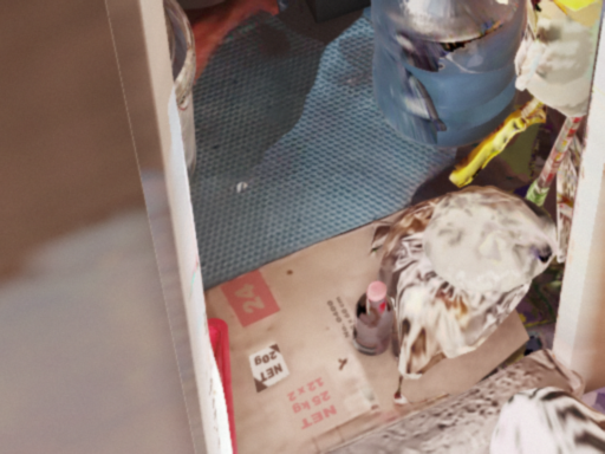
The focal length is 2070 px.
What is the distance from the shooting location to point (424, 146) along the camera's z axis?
146.78 inches

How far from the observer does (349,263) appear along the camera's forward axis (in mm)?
3598

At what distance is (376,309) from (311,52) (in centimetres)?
66.8

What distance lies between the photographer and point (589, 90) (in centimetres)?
288.0

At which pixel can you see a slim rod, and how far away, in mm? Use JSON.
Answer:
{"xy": [568, 134], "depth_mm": 3250}

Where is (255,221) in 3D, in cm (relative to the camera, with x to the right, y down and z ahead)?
(-8.3, -0.9, 365.8)

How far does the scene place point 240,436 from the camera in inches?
135.08

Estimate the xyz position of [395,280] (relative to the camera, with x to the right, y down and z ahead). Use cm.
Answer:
(15.5, 9.0, 345.4)

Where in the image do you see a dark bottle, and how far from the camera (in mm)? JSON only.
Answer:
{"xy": [371, 318], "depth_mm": 3389}

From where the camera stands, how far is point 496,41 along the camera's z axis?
3473 millimetres

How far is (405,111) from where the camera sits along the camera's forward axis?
364.6 centimetres

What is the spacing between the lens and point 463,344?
3.390 m

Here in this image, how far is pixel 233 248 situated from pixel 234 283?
0.246 ft

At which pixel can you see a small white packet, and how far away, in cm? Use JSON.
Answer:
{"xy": [272, 369], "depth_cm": 348.8}

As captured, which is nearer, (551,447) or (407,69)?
(551,447)

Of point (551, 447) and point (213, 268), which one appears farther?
point (213, 268)

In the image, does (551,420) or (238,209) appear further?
(238,209)

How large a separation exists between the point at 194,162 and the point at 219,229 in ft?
0.450

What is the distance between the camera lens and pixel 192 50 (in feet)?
11.299

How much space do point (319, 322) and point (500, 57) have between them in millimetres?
547
